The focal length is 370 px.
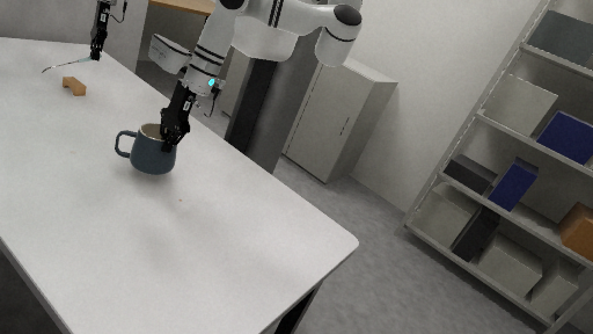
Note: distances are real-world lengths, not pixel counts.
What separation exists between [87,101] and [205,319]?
0.71 metres

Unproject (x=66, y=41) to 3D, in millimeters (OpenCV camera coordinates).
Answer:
(-784, -429, 1268)

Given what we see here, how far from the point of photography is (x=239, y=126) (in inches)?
51.27

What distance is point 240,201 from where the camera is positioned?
853 mm

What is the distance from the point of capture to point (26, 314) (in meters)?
1.20

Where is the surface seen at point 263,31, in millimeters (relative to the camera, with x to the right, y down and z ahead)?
(-87, -354, 975)

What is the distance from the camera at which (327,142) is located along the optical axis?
2.65 m

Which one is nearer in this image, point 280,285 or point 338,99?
point 280,285

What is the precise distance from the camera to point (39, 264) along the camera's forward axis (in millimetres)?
530

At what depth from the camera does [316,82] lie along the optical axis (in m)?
2.62

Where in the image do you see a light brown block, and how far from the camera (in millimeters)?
(78,88), 974 millimeters

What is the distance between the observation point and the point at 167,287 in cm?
57.9

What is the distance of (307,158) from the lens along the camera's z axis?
2.77 m

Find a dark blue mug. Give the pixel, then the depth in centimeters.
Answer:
(147, 154), 75.1 centimeters

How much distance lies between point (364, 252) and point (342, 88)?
1082 mm

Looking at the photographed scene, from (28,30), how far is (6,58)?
205 millimetres

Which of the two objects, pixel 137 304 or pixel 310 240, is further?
pixel 310 240

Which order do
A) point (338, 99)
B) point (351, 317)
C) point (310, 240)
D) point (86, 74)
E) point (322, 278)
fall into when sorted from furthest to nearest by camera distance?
point (338, 99)
point (351, 317)
point (86, 74)
point (310, 240)
point (322, 278)

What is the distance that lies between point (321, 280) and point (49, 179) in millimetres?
546
